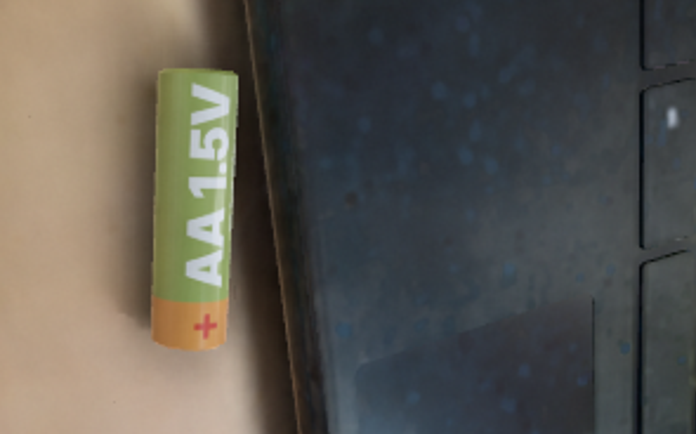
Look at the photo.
1. In three-dimensional space, how far apart are point [659, 161] and point [586, 402] in inches? No need to be exact.
The distance is about 2 inches.
2. What's the z-distance of point [326, 34] from the camera in inches? No need to be exact.
It's roughly 6 inches from the lens.
3. How far away from the viewer does point [586, 402] sit in inches? No need to be exact.
Estimated at 8 inches.
4. Farther one, the green battery located at [208, 166] or point [515, 194]?
The more distant is point [515, 194].
5. What's the range from the camera to point [541, 194] in inches? No need to be exact.
7 inches.
